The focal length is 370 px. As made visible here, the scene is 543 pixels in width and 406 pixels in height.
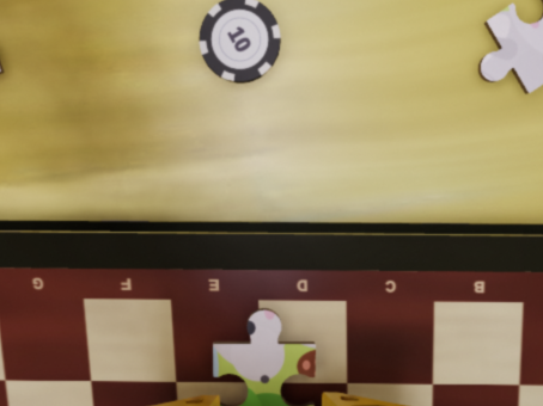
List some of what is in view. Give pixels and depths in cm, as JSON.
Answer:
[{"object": "round chip", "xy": [245, 57], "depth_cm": 18.2}]

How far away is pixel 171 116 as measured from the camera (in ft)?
0.613

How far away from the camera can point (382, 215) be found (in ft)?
0.631

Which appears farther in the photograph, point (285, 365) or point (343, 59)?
point (343, 59)

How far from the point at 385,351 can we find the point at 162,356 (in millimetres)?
93

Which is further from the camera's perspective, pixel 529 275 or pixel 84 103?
pixel 84 103

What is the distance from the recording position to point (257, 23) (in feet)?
0.593

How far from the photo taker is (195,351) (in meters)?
0.149

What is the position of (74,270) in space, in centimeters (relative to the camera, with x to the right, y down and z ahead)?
(-8.0, 2.8, 14.6)

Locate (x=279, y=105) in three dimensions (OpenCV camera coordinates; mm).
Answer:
(4, -49, 187)

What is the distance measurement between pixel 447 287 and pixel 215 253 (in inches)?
3.75

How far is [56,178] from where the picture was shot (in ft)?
0.617

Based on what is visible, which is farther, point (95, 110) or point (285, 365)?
point (95, 110)

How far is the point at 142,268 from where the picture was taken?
14.6cm

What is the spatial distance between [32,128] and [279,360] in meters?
0.167

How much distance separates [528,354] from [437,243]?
0.200 ft

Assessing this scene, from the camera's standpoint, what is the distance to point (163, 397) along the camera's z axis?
0.492ft

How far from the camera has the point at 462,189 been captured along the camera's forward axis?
0.630ft
